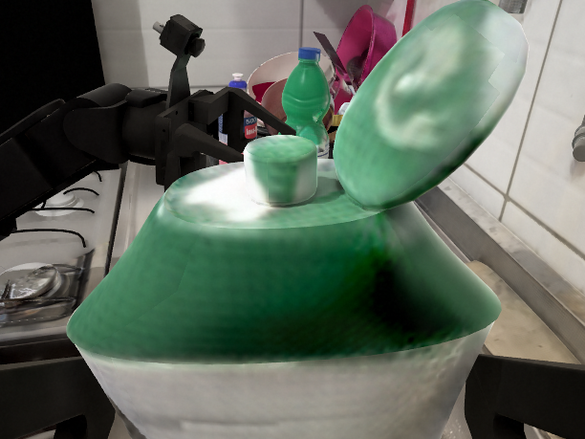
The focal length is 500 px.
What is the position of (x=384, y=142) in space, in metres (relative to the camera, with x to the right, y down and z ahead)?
(0.013, -0.011, 0.070)

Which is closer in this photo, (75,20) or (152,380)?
(152,380)

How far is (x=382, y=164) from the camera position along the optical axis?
0.227 ft

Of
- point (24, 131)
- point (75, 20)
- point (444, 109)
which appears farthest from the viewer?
point (75, 20)

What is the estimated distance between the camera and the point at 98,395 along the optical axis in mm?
98

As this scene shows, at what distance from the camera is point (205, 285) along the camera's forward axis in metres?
0.07

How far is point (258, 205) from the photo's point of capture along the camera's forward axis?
3.00 inches

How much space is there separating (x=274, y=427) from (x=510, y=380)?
41 millimetres

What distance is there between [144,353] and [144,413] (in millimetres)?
14

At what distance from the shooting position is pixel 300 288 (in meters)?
0.07

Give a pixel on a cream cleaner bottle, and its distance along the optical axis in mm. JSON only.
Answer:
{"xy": [377, 326], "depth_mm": 75}

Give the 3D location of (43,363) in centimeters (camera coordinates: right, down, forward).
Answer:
(-3.9, 2.3, 7.8)

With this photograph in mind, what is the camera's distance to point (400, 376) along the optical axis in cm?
8.2

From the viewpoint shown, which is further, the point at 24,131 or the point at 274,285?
the point at 24,131

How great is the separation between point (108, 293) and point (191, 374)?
0.02 meters

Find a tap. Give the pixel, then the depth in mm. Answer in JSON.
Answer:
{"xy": [582, 149], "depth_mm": 490}

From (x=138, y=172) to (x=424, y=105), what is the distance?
3.326 feet

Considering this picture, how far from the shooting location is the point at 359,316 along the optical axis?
73 mm

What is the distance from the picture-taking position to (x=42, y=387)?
0.08 m
